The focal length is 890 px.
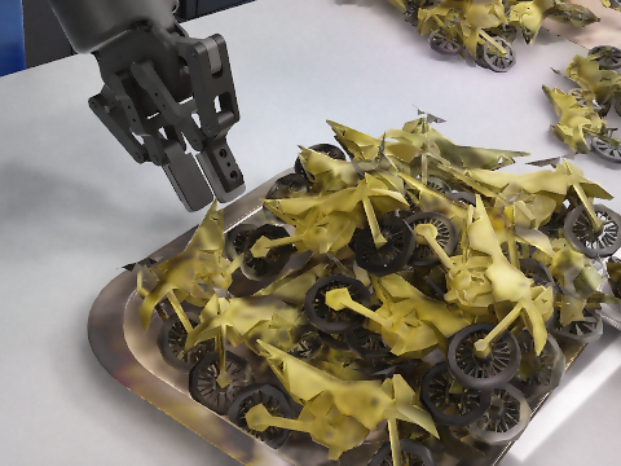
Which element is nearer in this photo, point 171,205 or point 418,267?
point 418,267

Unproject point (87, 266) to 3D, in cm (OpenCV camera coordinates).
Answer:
(-14.6, 2.2, 58.9)

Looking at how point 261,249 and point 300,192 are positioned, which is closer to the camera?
point 261,249

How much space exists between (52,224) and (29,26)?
3.441ft

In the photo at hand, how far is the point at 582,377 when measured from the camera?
56.0 cm

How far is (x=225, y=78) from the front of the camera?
1.834 ft

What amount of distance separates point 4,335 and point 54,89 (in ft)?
0.936

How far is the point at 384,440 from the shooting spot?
0.502 metres

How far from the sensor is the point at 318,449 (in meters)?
0.492

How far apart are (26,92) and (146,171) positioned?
14.7 cm

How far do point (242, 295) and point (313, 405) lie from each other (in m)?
0.123

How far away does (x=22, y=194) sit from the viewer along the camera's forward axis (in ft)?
2.096

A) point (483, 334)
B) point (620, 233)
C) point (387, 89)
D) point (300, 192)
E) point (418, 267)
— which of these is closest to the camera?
point (483, 334)

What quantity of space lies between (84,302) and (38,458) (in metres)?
0.119

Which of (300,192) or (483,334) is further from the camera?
(300,192)

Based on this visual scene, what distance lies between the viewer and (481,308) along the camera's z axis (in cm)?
47.4

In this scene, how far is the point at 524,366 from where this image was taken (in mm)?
491

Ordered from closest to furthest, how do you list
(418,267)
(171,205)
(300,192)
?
(418,267) → (300,192) → (171,205)

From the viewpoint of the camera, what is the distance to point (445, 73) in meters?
0.859

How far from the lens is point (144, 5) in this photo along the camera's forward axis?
0.552 meters

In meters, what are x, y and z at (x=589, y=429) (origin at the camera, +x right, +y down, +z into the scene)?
(0.166, 0.117, 0.528)

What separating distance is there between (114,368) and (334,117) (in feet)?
1.141

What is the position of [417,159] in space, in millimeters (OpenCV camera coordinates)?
(75, -51, 625)
